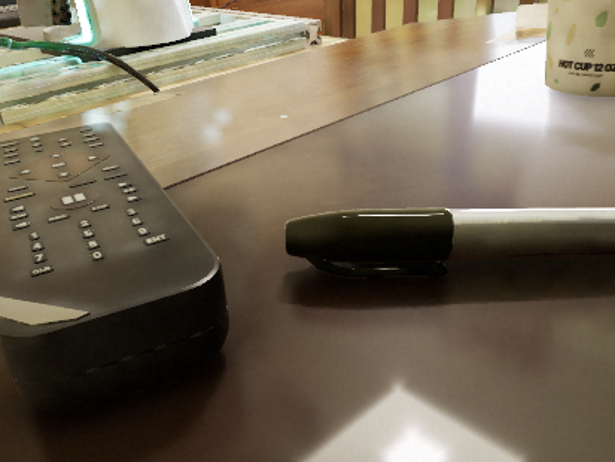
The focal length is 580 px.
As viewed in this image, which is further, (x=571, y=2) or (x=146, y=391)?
(x=571, y=2)

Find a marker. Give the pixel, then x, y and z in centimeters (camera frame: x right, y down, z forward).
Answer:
(474, 242), at (5.0, 0.4, 17.6)

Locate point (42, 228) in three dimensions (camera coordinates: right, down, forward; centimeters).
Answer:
(-7.8, 0.0, 16.8)

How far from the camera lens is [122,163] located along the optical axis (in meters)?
0.21

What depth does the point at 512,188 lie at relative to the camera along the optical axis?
9.44 inches

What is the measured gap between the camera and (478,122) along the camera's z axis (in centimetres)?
31.6

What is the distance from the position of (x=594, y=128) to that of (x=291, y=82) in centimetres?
27.8

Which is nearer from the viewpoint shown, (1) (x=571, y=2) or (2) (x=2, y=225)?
(2) (x=2, y=225)

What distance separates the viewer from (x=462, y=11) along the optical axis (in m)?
1.42

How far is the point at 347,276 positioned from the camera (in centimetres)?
18.2

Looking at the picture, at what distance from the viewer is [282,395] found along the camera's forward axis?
0.458 ft

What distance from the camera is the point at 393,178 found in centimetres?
25.7

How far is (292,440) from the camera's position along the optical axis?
0.416 ft

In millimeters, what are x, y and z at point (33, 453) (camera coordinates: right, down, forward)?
(-62, 51, 127)

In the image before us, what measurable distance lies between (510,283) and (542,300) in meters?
0.01

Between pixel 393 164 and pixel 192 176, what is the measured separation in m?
0.09

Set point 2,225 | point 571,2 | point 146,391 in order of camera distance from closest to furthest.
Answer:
point 146,391
point 2,225
point 571,2

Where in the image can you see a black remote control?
(73, 301)

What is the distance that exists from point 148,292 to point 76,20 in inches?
27.40
